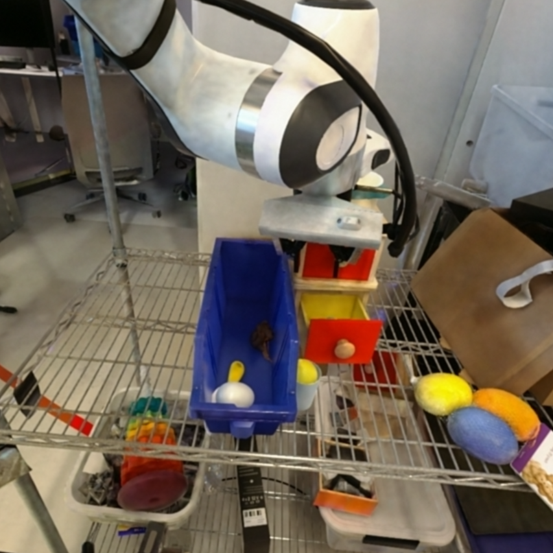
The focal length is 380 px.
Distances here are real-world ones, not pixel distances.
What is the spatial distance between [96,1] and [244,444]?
1017mm

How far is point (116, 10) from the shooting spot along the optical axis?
0.23 meters

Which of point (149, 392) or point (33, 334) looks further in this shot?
point (33, 334)

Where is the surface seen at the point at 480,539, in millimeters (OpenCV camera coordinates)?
(421, 548, 789)

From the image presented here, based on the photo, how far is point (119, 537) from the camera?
1002mm

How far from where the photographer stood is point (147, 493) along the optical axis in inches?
30.92

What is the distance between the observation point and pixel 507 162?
1.09 m

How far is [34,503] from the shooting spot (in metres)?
0.60

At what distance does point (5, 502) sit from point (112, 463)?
0.44 meters

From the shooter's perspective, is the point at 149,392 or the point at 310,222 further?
the point at 149,392

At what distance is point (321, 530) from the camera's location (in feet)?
3.54

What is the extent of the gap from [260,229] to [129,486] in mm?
683

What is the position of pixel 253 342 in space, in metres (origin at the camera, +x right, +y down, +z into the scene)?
(-0.041, 0.116, 0.652)

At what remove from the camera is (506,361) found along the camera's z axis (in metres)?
0.62

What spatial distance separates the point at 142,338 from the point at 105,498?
895mm

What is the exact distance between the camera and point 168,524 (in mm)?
819

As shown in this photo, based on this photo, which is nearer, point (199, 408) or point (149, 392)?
point (199, 408)
